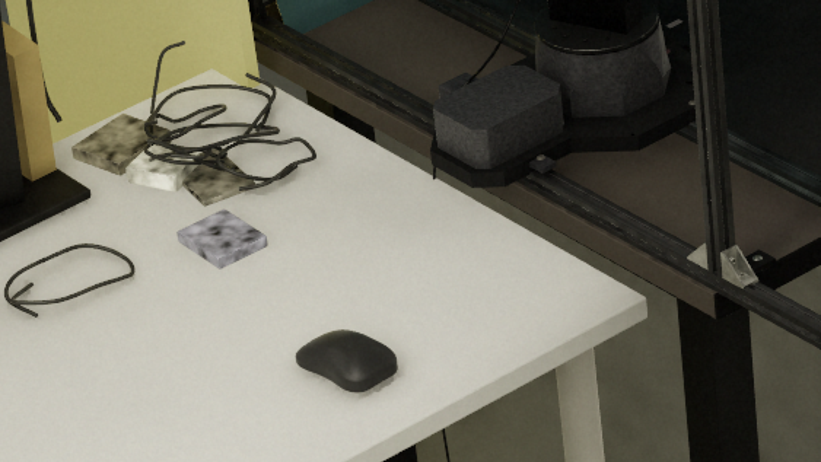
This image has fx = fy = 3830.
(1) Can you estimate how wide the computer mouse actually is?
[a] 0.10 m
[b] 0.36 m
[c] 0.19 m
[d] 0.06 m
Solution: d
